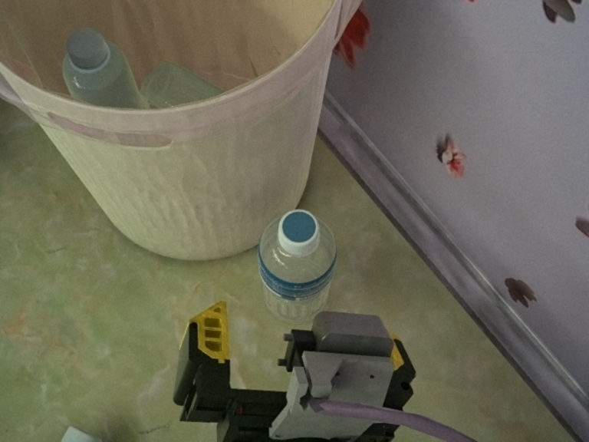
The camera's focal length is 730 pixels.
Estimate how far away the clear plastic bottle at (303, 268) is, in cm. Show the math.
True size ≈ 6.1 cm
Edge pixels: (259, 268), (335, 268)
Size in the image = 335 - 259 = 76 px
Depth = focal length · true size / size in the image = 730 · 6.1 / 76 = 58.6 cm
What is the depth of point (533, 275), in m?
0.640
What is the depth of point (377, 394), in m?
0.402
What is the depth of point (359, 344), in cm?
39.5
